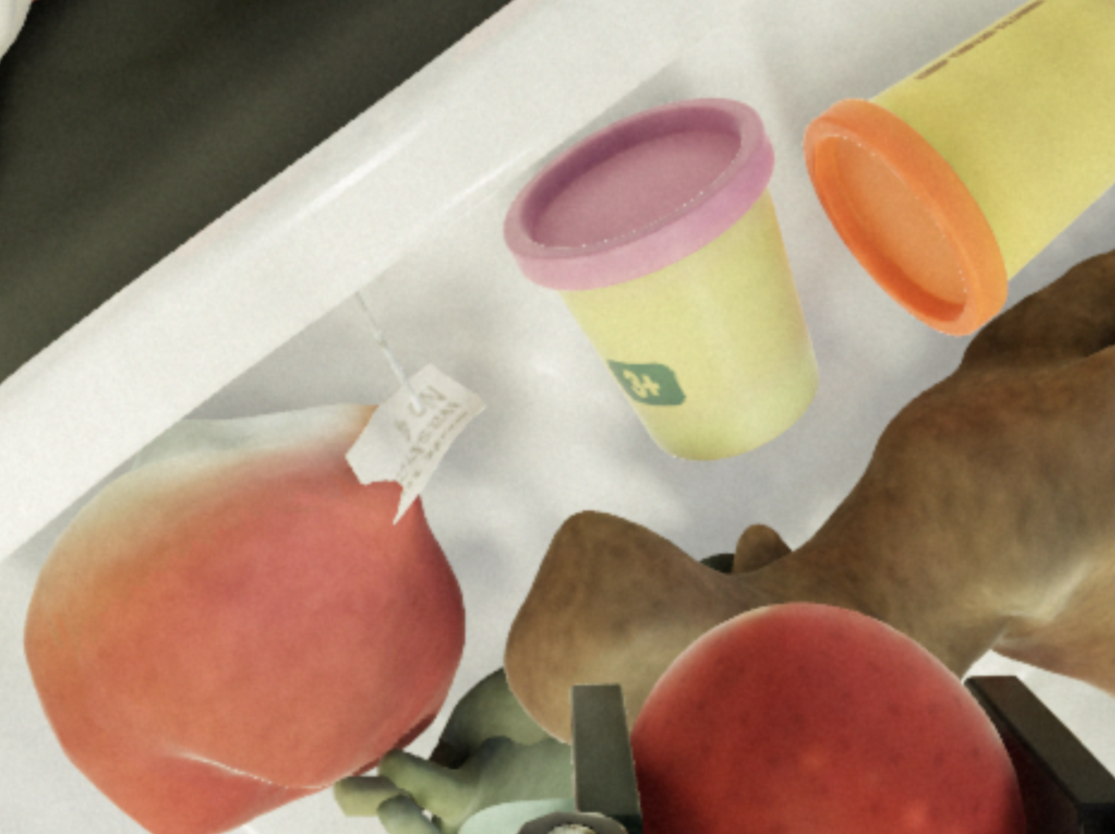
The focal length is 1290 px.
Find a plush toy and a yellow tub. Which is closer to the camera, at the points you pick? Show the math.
Plush toy: pixel (202, 667), depth ≈ 20.9 cm
Yellow tub: pixel (1075, 97), depth ≈ 23.3 cm
Comparison: 20.9 < 23.3
Closer: plush toy
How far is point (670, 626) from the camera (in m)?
0.222
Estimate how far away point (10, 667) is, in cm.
27.9
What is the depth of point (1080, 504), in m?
0.240
